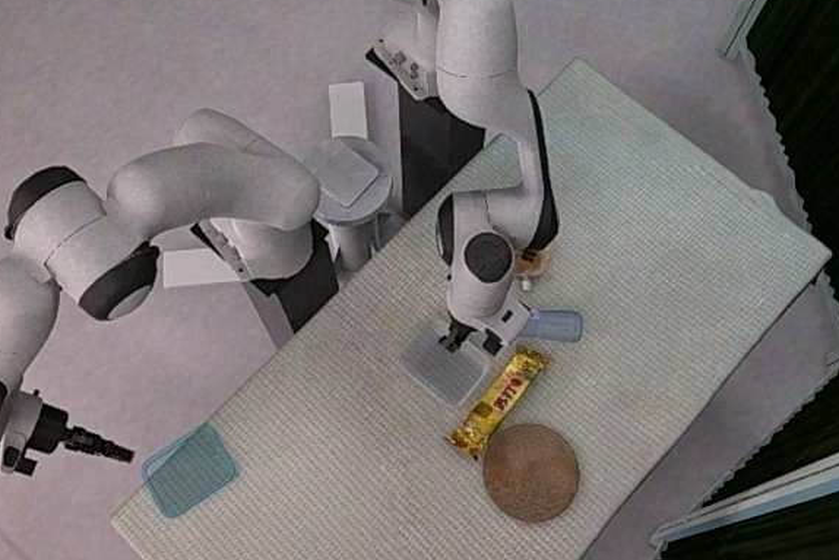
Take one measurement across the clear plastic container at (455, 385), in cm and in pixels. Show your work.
True size ≈ 14.5 cm
Opposite edges: (412, 337), (477, 389)
Apparent size = √((477 - 412)² + (389 - 337)²) = 83 px
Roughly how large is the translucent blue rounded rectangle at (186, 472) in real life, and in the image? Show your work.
True size ≈ 14.3 cm
Opposite edges: (152, 495), (224, 448)
Apparent size = √((224 - 152)² + (495 - 448)²) = 86 px
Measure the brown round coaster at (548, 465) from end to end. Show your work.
True size ≈ 16.3 cm
Opposite edges: (531, 424), (531, 523)
Apparent size = 523 - 424 = 99 px
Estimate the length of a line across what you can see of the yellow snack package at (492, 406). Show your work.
True size ≈ 21.7 cm
Opposite edges: (460, 449), (534, 351)
Apparent size = √((534 - 460)² + (449 - 351)²) = 123 px
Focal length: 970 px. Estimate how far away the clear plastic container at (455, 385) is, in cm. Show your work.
Distance from the camera = focal length × true size / apparent size = 970 × 14.5 / 83 = 169.5 cm
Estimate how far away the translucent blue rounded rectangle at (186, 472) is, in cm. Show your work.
Distance from the camera = focal length × true size / apparent size = 970 × 14.3 / 86 = 161.3 cm
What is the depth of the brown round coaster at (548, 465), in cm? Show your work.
Distance from the camera = focal length × true size / apparent size = 970 × 16.3 / 99 = 159.7 cm
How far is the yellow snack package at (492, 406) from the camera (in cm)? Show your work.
Distance from the camera = focal length × true size / apparent size = 970 × 21.7 / 123 = 171.1 cm
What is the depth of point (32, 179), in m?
1.226
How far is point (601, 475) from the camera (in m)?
1.644
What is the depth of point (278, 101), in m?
2.762
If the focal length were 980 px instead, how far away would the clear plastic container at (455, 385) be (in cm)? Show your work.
Distance from the camera = focal length × true size / apparent size = 980 × 14.5 / 83 = 171.2 cm
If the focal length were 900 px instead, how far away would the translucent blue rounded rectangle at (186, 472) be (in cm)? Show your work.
Distance from the camera = focal length × true size / apparent size = 900 × 14.3 / 86 = 149.7 cm
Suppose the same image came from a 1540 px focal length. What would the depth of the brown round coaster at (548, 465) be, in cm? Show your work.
Distance from the camera = focal length × true size / apparent size = 1540 × 16.3 / 99 = 253.6 cm
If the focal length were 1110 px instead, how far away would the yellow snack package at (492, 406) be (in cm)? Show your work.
Distance from the camera = focal length × true size / apparent size = 1110 × 21.7 / 123 = 195.8 cm
